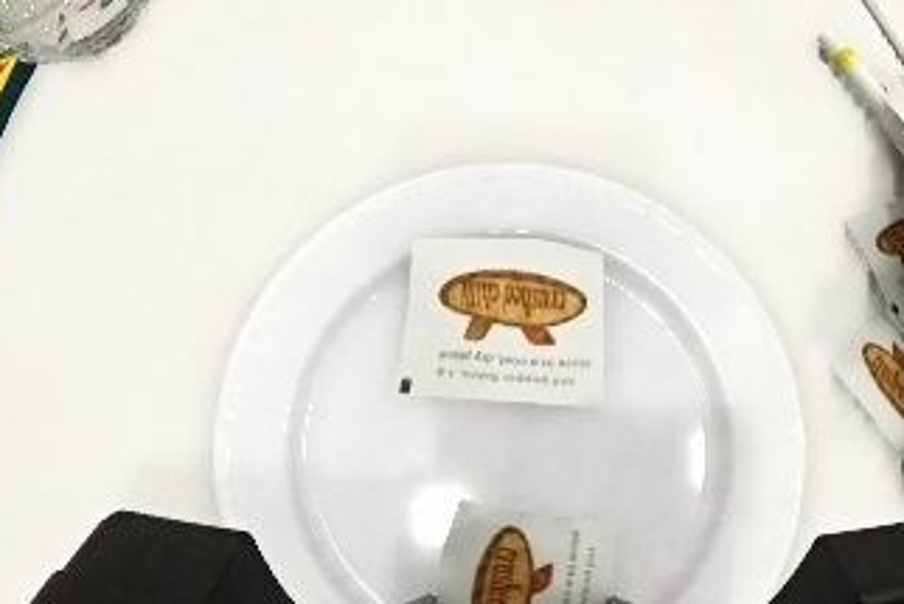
The true width of the condiment packet @ (546, 346) is 61 mm.
The condiment packet @ (546, 346) has a depth from the camera of 168 mm.
